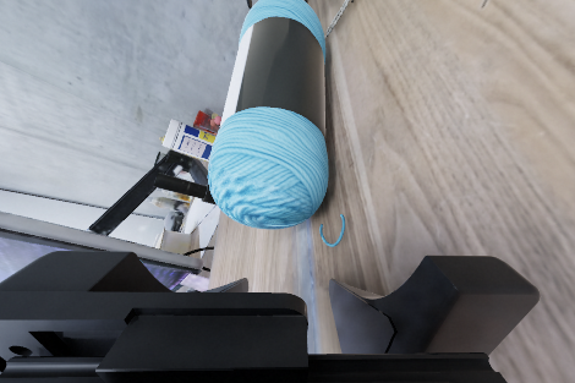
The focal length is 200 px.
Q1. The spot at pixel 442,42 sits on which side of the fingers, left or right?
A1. right

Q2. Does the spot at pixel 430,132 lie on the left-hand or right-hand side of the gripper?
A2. right

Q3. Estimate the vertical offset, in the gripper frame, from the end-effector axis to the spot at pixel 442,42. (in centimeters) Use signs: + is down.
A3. -15.8

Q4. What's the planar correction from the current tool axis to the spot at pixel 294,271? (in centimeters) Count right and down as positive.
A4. [0.3, 2.9]

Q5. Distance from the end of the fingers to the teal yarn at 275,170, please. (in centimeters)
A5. 8.4

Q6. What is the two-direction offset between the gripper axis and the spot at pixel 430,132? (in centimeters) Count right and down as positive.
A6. [9.6, -10.3]

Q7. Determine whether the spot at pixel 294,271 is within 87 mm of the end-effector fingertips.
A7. yep

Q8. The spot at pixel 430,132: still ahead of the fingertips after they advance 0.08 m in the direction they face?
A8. nope

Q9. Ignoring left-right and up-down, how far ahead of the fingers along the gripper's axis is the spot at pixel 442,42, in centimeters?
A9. 7.5

